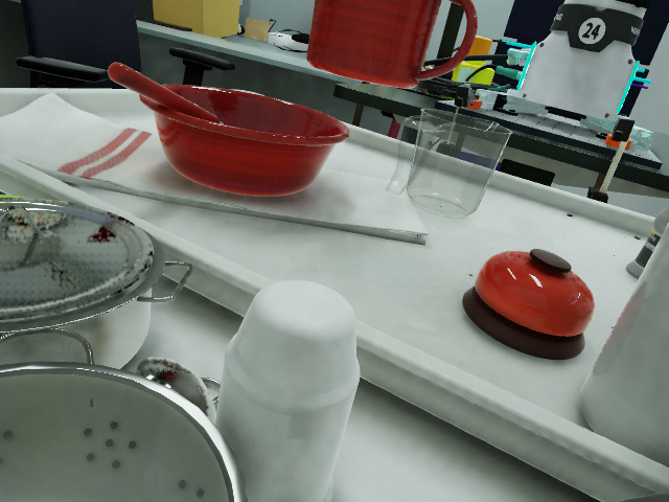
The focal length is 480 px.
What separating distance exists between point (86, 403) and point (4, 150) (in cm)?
27.6

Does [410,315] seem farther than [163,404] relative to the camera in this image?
Yes

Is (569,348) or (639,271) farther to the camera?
(639,271)

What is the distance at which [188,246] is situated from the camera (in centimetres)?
23.0

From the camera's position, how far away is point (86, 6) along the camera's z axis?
57.78 inches

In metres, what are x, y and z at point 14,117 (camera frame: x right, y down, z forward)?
(-0.248, -0.103, 0.375)

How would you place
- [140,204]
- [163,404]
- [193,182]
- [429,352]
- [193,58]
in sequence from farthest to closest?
1. [193,58]
2. [193,182]
3. [140,204]
4. [429,352]
5. [163,404]

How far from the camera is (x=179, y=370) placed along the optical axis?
6.22 inches

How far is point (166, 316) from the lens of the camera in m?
0.228

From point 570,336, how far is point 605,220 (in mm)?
324

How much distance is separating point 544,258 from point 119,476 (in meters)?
0.223

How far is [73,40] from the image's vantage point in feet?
4.670

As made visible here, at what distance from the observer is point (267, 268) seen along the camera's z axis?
28.1 cm

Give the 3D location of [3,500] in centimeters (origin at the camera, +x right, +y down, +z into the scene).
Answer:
(-8.5, 6.4, 12.5)

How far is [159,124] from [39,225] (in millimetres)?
168

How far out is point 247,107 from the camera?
0.453 meters

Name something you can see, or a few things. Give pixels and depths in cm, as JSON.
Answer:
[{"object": "red bowl", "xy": [287, 139], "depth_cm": 32.4}, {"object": "red mug", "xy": [376, 46], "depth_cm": 29.5}, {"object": "clear cup", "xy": [459, 154], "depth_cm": 40.4}]

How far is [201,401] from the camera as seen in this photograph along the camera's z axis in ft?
0.510
